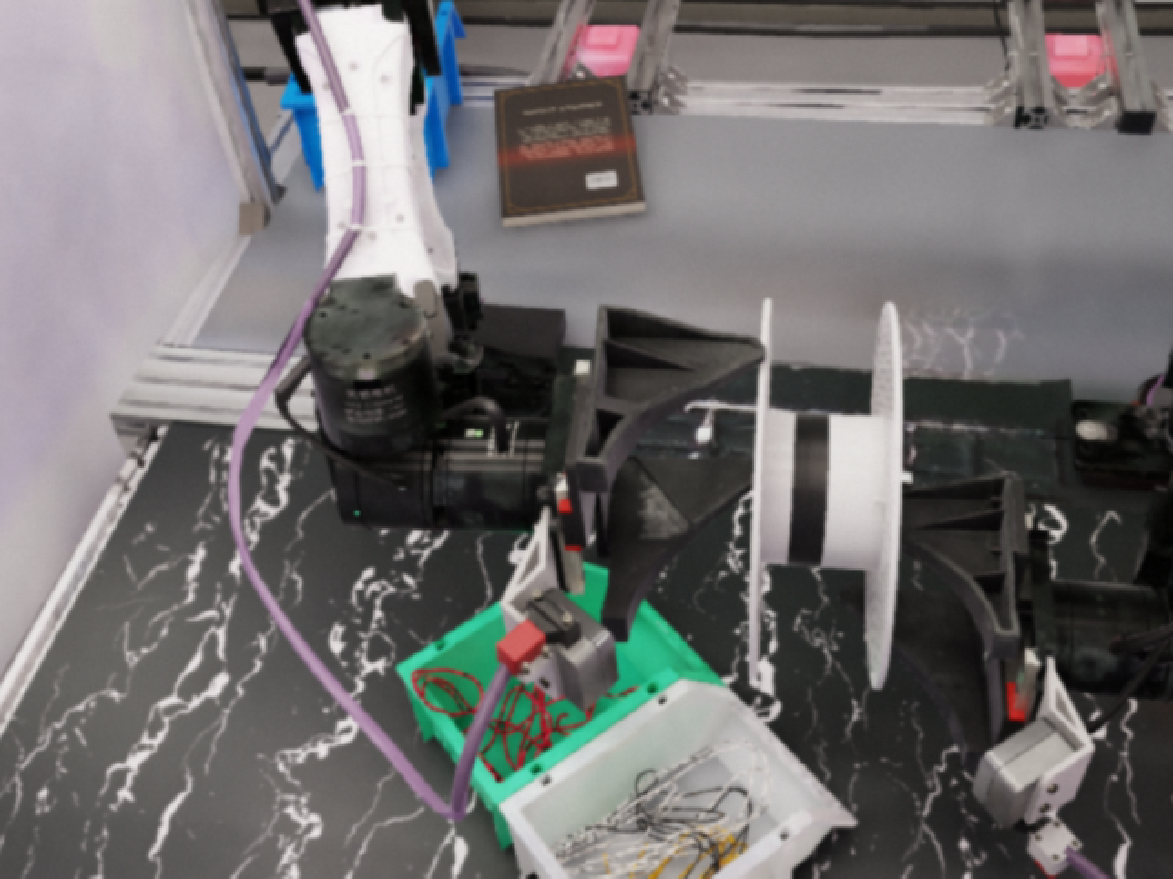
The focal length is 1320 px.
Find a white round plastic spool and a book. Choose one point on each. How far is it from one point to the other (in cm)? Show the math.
White round plastic spool: pixel (813, 505), depth ≈ 65.7 cm
Book: pixel (569, 159), depth ≈ 134.9 cm
Offset across the image ≈ 29.9 cm
Depth offset = 134.9 - 65.7 = 69.2 cm
Distance = √(offset across the image² + depth offset²) = √(29.9² + 69.2²) = 75.4 cm
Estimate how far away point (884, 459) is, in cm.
65.6
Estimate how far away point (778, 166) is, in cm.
135.1
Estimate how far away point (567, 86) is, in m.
1.419
